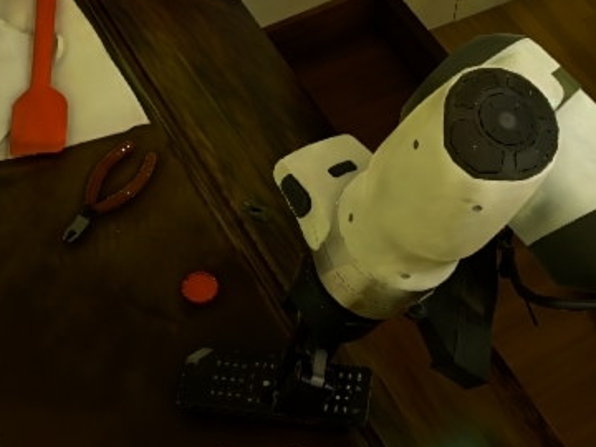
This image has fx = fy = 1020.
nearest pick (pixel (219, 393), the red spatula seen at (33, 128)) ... pixel (219, 393)
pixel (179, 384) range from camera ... 904 millimetres
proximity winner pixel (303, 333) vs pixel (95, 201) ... pixel (303, 333)
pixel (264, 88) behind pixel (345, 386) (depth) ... 429 millimetres
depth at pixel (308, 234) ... 676 millimetres
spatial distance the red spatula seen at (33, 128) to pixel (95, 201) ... 108 millimetres
